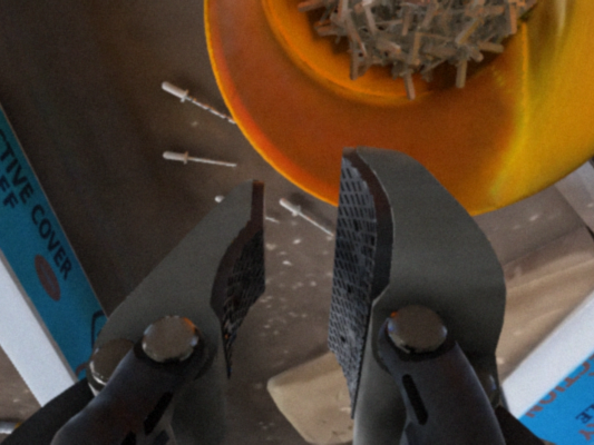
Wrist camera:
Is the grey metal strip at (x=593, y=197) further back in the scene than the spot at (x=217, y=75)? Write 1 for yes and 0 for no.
1
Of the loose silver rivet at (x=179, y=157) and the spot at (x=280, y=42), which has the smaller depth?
the spot at (x=280, y=42)
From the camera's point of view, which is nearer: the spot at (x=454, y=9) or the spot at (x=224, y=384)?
the spot at (x=224, y=384)
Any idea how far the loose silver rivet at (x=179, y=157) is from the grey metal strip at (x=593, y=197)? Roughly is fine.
19 centimetres
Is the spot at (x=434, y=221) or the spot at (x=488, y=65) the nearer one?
the spot at (x=434, y=221)
